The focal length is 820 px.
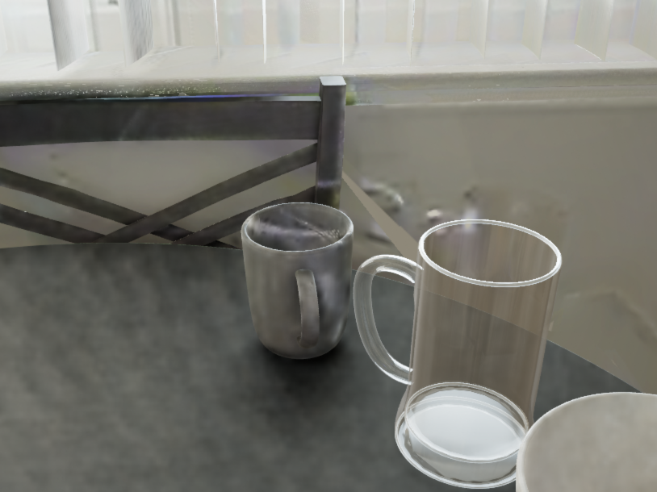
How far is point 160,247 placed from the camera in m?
0.836

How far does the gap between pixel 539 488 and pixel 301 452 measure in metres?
0.166

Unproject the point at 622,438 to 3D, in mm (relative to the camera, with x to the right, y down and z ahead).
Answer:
(183, 120, 509)

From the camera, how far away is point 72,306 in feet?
2.396

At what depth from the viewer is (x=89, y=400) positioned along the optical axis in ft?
2.007

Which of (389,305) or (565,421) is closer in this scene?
(565,421)

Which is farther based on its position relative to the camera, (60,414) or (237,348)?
(237,348)

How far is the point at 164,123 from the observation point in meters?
0.918

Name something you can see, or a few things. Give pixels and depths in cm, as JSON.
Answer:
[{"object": "grey mug", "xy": [311, 236], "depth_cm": 68.9}, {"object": "clear glass mug", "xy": [485, 270], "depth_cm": 55.9}, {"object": "chair", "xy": [264, 118], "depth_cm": 90.1}]

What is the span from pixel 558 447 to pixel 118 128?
2.036 feet

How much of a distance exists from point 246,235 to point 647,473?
12.74 inches

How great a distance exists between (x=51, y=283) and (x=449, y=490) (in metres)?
0.429

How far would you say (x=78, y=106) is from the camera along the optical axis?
89.3cm

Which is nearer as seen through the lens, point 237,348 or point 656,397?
point 656,397

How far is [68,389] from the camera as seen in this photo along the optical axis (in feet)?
2.042

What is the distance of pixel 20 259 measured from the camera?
806 millimetres

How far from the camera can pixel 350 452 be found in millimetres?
570

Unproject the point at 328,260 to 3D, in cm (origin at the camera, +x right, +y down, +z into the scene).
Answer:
(0.0, 1.1, 61.6)
